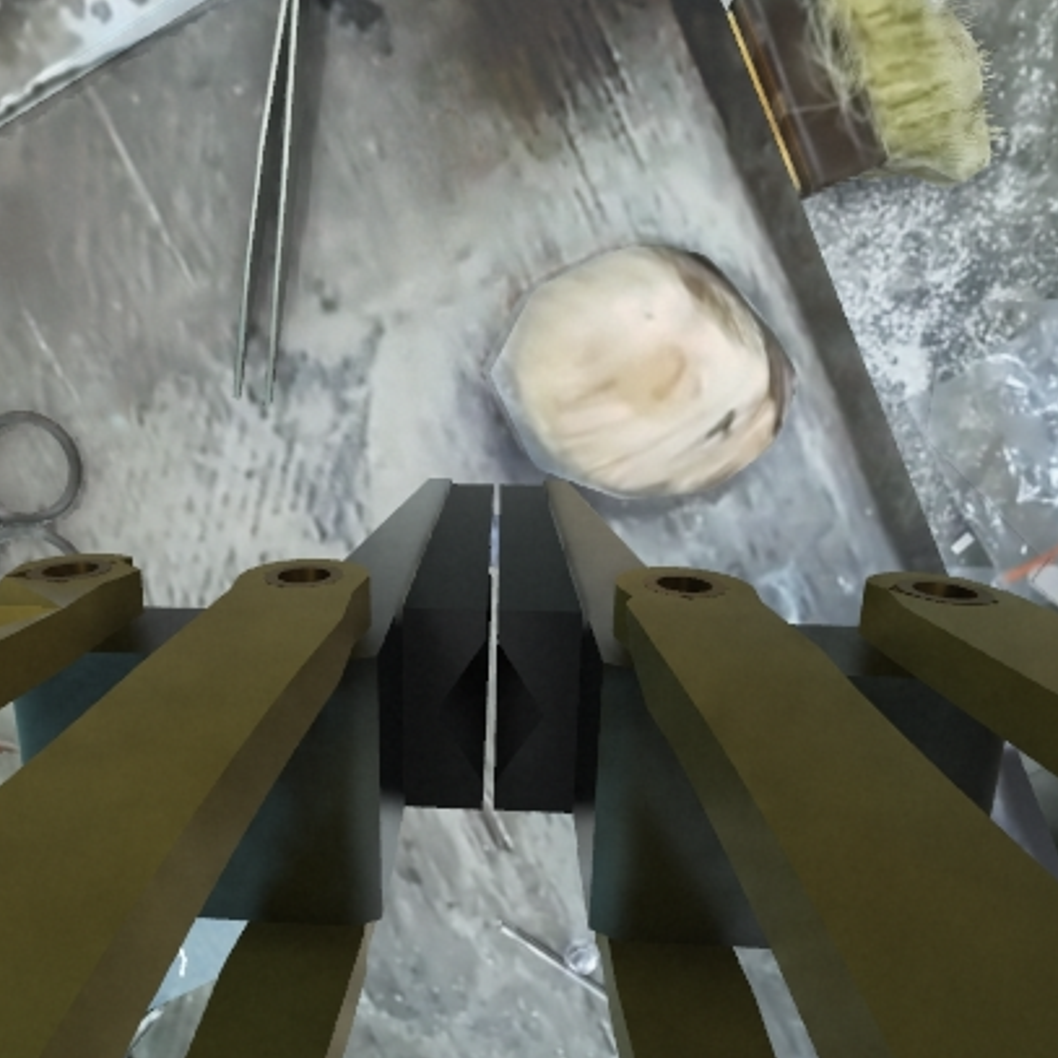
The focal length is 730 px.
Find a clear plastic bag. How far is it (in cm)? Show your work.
Position in the image: (1012, 422)
Endpoints: (1021, 302), (1021, 537)
Apparent span = 537 − 302 = 235 px
Physical span ≈ 9.0 cm
Distance from the camera = focal length × physical span / apparent span = 730 × 9.0 / 235 = 28.0 cm
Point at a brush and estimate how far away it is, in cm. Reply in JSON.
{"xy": [827, 76], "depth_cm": 25.0}
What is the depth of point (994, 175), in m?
0.268
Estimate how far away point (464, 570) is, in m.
0.077
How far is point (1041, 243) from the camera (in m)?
0.270
